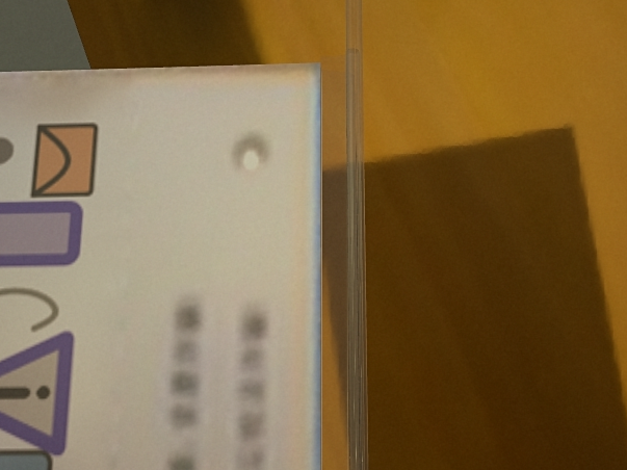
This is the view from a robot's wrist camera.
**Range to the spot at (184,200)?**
Along the camera's viewing axis, the spot at (184,200) is 13.0 centimetres out.

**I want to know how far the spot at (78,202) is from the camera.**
The depth of the spot at (78,202) is 13.1 centimetres.

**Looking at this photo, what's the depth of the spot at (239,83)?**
Along the camera's viewing axis, the spot at (239,83) is 13.4 centimetres out.

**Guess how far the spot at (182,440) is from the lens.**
The spot at (182,440) sits 12.1 centimetres from the camera.

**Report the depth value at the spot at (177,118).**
The camera sees the spot at (177,118) at a depth of 13.4 centimetres.

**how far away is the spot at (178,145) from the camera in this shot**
The camera is separated from the spot at (178,145) by 13.3 centimetres.

